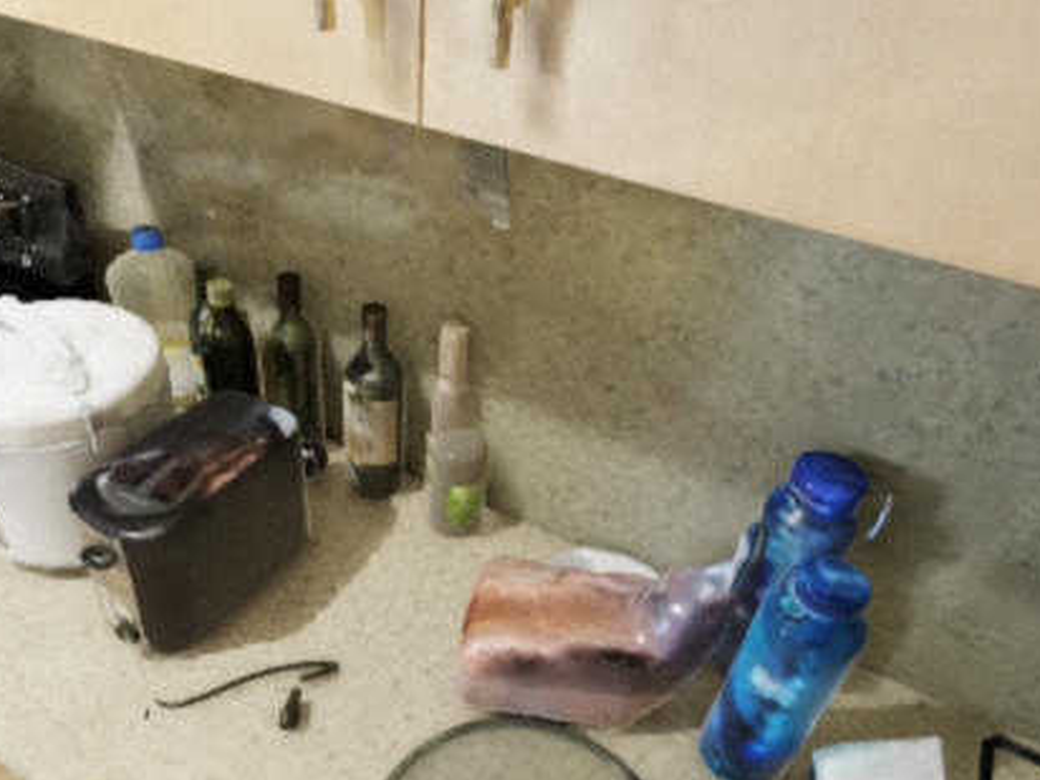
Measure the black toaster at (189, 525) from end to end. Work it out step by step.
True span ≈ 27.2 cm
Endpoints: (94, 590), (302, 451)
Apparent span = √((302 − 94)² + (590 − 451)²) = 250 px
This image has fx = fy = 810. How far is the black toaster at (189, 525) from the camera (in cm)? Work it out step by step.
Depth = focal length × true span ÷ apparent span = 810 × 27.2 ÷ 250 = 88.1 cm
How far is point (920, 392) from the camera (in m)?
0.765
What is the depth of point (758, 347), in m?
0.818
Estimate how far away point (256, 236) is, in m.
1.072
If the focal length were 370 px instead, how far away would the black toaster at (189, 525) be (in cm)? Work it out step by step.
Depth = focal length × true span ÷ apparent span = 370 × 27.2 ÷ 250 = 40.3 cm
